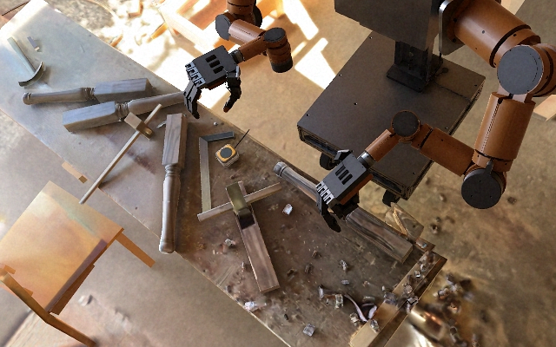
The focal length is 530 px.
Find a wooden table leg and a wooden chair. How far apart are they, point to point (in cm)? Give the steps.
Wooden table leg: at (130, 86), depth ~ 200.6 cm
Wooden chair: at (63, 232), depth ~ 210.7 cm
Difference in the image plane ~ 63.5 cm
Depth difference = 210.7 - 200.6 = 10.1 cm
Distance = sqrt(difference in the image plane**2 + depth difference**2) = sqrt(63.5**2 + 10.1**2) = 64.3 cm
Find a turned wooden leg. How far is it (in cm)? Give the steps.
Position in the image: (367, 223)
Edge pixels: (371, 242), (383, 225)
Span in pixels = sqrt((383 - 371)**2 + (242 - 225)**2) = 21 px
Physical span ~ 6.5 cm
Distance = focal length * physical span / span in pixels = 530 * 6.5 / 21 = 164.0 cm
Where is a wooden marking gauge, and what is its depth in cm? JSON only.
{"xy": [136, 123], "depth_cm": 186.6}
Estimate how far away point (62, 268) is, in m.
2.034
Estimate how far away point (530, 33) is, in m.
1.339
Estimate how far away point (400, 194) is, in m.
2.128
